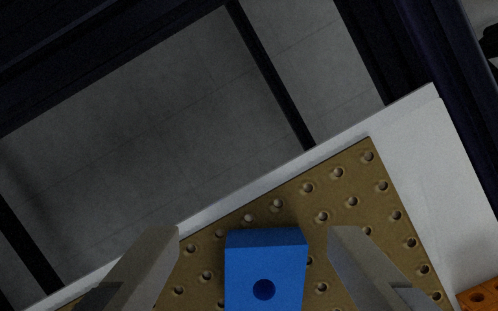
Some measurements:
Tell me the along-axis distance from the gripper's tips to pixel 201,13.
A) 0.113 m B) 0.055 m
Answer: A)
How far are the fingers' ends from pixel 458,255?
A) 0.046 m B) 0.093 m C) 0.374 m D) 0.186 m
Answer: D)
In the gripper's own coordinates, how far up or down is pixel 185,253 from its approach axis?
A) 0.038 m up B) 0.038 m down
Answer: B)
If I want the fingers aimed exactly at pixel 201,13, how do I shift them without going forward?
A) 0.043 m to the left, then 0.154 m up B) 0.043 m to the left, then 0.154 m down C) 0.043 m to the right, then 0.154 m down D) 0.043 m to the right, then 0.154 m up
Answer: A)
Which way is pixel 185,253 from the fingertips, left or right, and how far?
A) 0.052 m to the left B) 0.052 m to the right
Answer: A)
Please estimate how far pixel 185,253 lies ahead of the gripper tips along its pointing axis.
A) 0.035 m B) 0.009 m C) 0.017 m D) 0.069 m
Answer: D)
